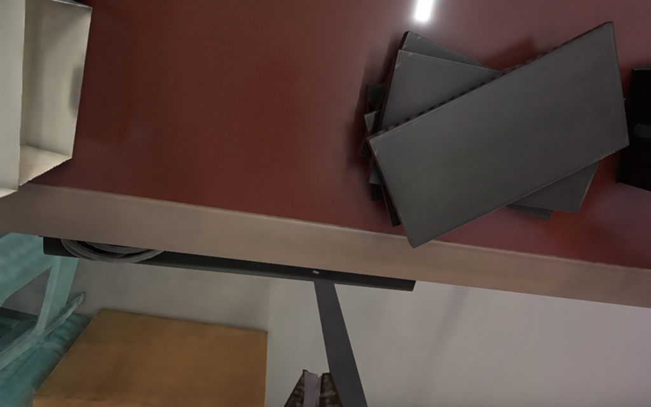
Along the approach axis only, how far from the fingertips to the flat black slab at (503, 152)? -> 0.160 m
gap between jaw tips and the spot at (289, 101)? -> 0.197 m
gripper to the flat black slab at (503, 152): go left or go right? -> Right
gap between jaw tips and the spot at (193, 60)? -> 0.218 m
